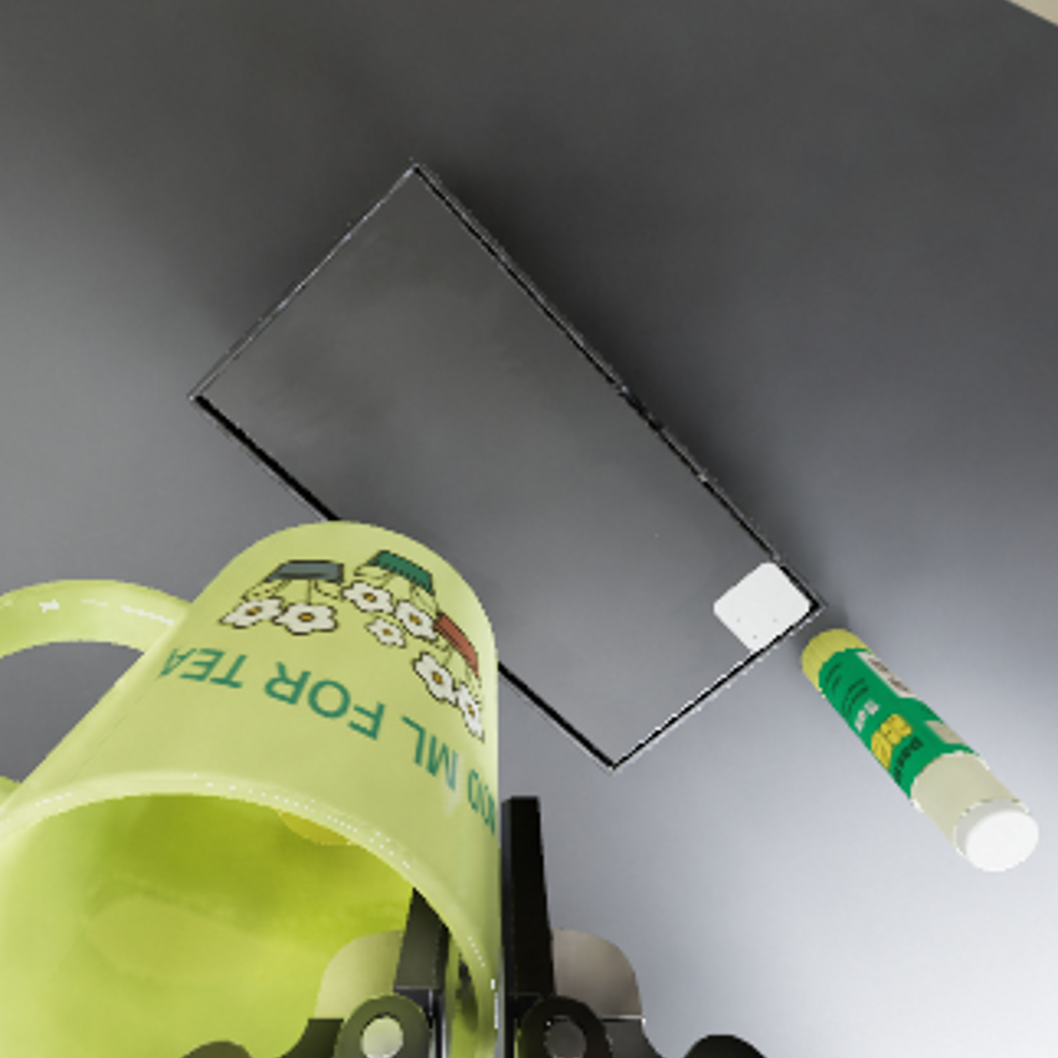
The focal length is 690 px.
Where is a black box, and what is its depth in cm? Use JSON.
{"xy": [427, 371], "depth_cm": 21.1}
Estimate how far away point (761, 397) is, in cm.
29.6
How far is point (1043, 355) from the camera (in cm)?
29.7
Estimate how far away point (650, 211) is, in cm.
27.3
